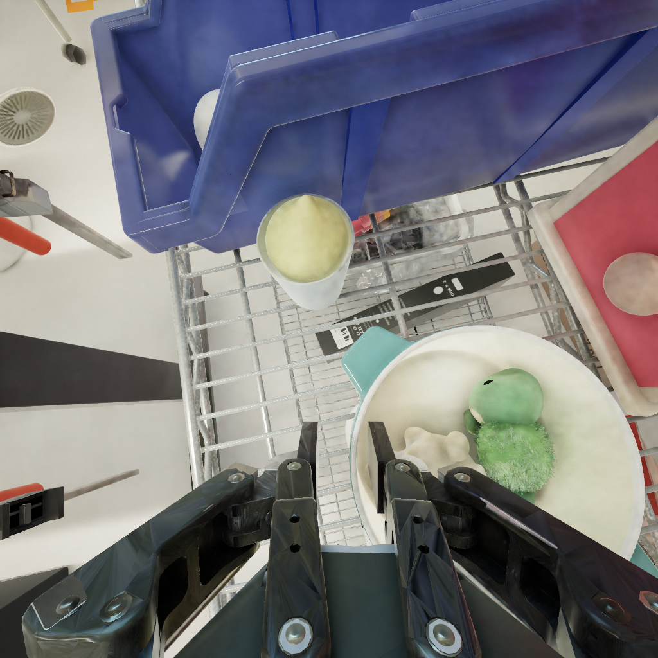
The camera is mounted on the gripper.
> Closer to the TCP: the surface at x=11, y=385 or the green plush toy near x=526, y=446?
I'd say the green plush toy near x=526, y=446.
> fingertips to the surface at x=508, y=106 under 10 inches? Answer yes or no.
yes
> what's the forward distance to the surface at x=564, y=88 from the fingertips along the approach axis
About 0.5 inches.
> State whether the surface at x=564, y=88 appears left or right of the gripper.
For the surface at x=564, y=88, it's right.
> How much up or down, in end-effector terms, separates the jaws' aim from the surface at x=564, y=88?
You need 6.5 inches up.
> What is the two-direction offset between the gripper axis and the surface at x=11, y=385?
Shift 13.6 inches left and 1.3 inches down.
